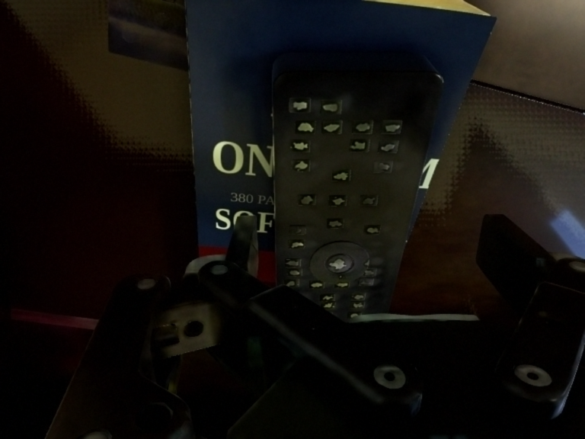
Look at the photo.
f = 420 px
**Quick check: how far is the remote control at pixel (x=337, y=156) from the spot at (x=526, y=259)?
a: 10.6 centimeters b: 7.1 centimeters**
b

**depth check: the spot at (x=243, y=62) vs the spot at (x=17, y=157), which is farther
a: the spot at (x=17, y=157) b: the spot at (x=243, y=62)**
a

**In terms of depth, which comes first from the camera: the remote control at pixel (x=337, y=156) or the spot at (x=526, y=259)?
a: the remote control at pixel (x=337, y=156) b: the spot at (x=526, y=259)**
b

